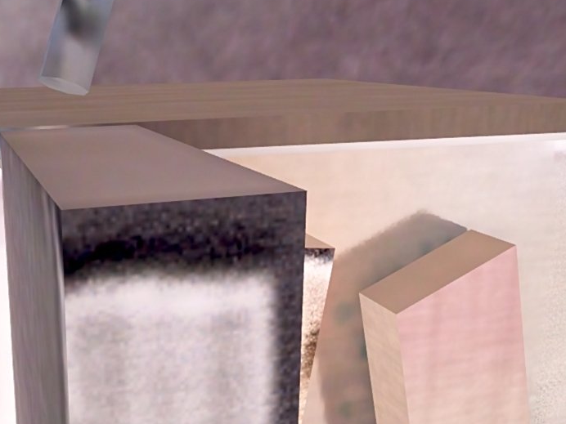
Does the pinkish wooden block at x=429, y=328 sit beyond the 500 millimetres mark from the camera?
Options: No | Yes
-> No
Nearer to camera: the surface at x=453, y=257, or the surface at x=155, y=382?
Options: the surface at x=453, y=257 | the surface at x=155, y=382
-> the surface at x=155, y=382
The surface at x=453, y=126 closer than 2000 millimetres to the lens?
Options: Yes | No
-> Yes
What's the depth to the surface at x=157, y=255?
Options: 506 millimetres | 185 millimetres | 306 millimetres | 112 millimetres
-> 112 millimetres
